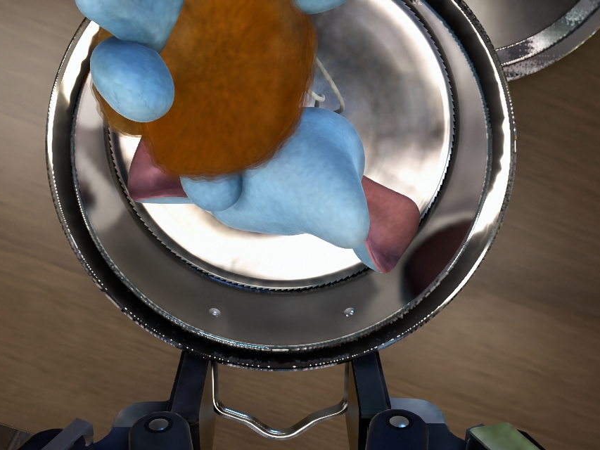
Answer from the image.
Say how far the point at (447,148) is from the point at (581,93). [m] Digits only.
0.059
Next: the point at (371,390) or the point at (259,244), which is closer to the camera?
point at (371,390)
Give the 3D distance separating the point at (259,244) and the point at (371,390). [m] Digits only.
0.051
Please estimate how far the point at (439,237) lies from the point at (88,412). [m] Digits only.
0.144
